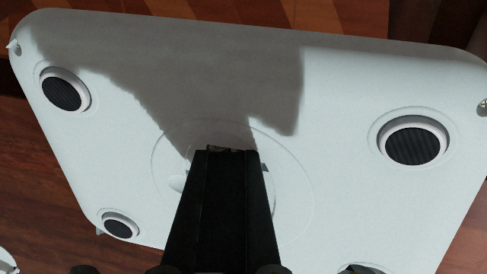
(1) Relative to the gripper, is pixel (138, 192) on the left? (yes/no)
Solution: Yes.
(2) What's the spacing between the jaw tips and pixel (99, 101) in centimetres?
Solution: 5.6 cm.
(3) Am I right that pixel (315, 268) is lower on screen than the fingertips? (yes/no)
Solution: Yes.
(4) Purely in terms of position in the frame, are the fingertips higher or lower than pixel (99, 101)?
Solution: Lower.
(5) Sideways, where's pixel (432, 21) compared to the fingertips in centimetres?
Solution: Right by 13.0 cm.
